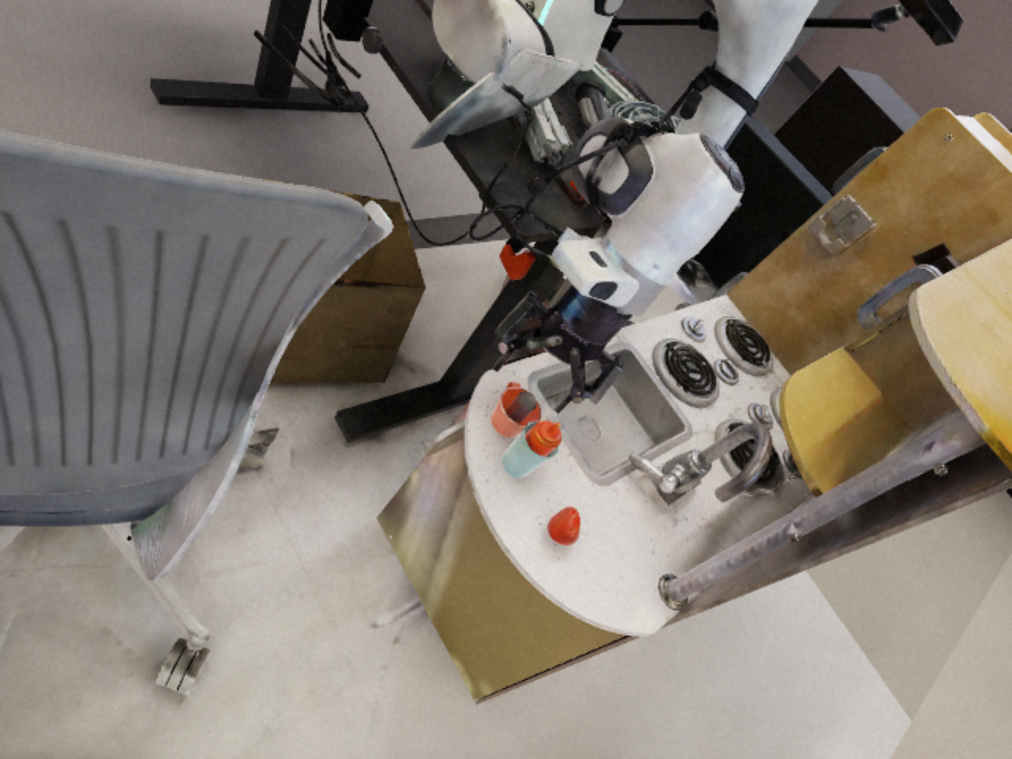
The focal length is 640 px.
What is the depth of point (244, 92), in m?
1.730
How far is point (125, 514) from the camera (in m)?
0.689
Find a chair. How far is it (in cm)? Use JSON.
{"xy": [141, 405], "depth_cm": 55.5}
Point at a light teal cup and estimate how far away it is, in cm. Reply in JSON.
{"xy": [514, 465], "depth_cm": 77.1}
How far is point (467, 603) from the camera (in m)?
1.116
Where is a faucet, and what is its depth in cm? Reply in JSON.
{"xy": [755, 429], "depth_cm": 76.7}
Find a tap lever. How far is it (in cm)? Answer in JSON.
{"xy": [645, 467], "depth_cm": 86.0}
